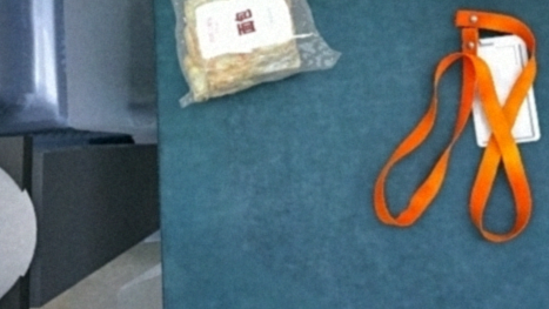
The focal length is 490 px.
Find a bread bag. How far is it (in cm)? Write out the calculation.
Pixel: (283, 34)
Opposite edges: (176, 46), (311, 10)
Size in the image = sqrt((311 - 176)^2 + (46 - 10)^2) = 140 px
Actual size ≈ 11.7 cm
Depth = focal length * actual size / size in the image = 490 * 11.7 / 140 = 41.0 cm
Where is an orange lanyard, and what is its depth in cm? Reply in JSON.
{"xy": [497, 125], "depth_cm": 43.9}
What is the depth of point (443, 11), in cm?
46.0
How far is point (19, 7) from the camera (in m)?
0.497
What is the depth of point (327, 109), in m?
0.455
